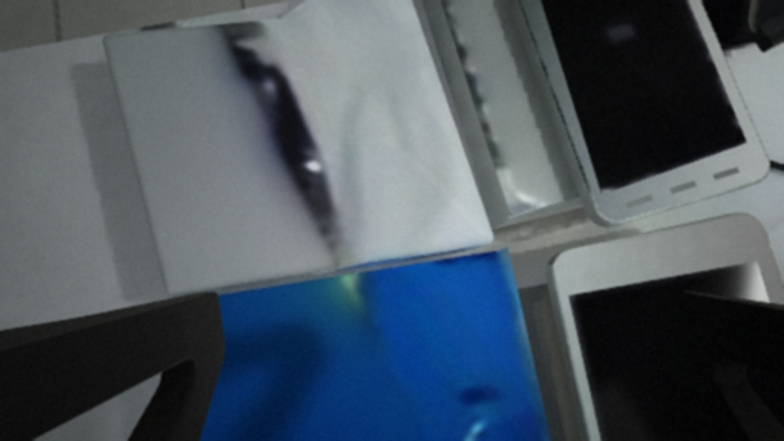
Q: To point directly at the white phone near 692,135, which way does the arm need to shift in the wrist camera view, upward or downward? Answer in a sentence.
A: To line up on the white phone near 692,135, the camera view shows the gripper should go up.
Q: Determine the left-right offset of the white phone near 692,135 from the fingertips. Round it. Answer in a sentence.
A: Seen from the wrist camera, the white phone near 692,135 is offset from the fingertips by 10 centimetres right.
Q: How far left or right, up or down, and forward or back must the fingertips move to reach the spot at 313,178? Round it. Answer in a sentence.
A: Measured from the fingertips in the gripper frame, the spot at 313,178 lies 4 centimetres left, 0 centimetres up and 10 centimetres forward.
